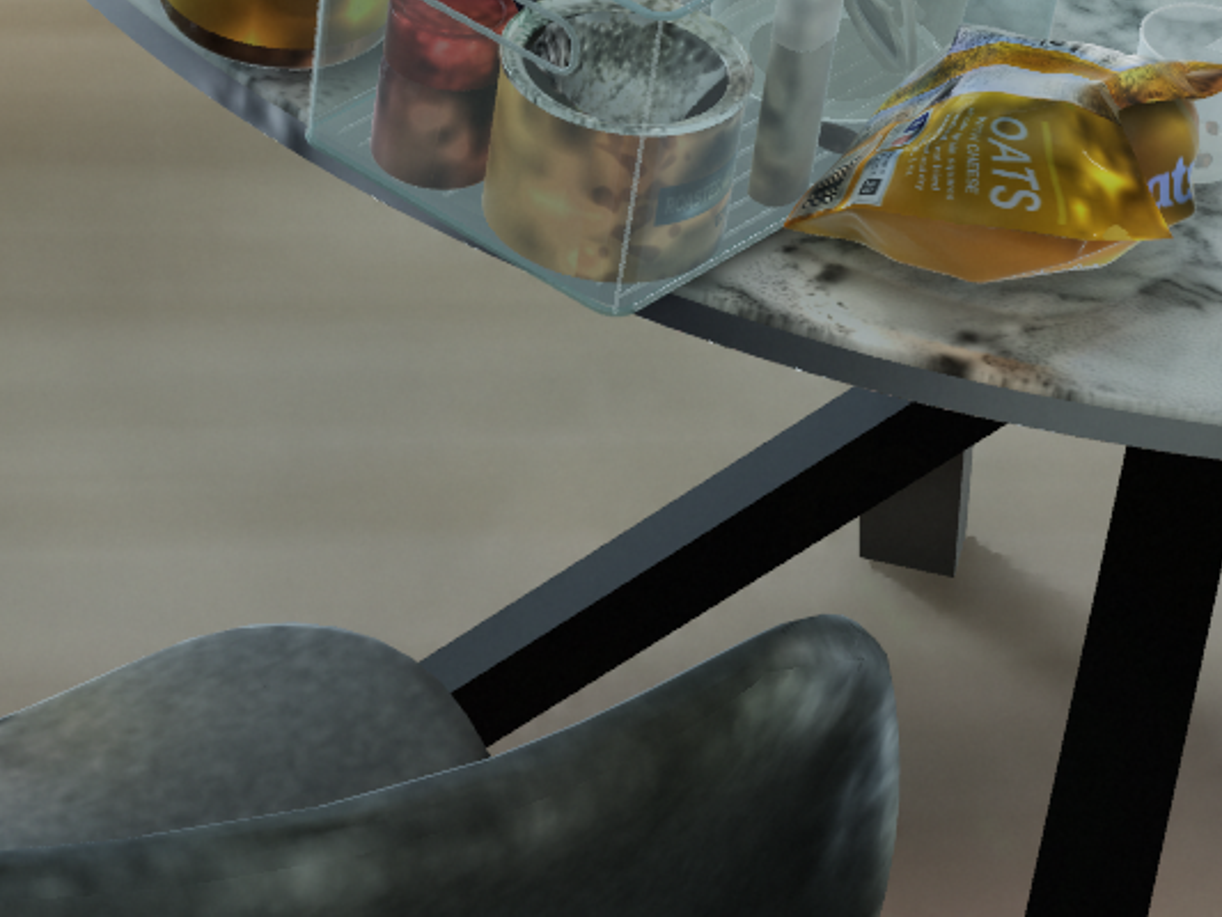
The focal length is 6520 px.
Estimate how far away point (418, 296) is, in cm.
347.2
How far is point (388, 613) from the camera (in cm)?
323.7
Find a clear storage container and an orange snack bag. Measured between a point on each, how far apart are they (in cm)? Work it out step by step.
Clear storage container: at (427, 90), depth ≈ 217.9 cm
Orange snack bag: at (1005, 182), depth ≈ 218.0 cm
Difference in the image plane ≈ 19.5 cm
Depth difference = 218.0 − 217.9 = 0.1 cm
Straight-line distance = √(difference in the image plane² + depth difference²) = √(19.5² + 0.1²) = 19.5 cm
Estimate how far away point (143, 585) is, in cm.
322.4
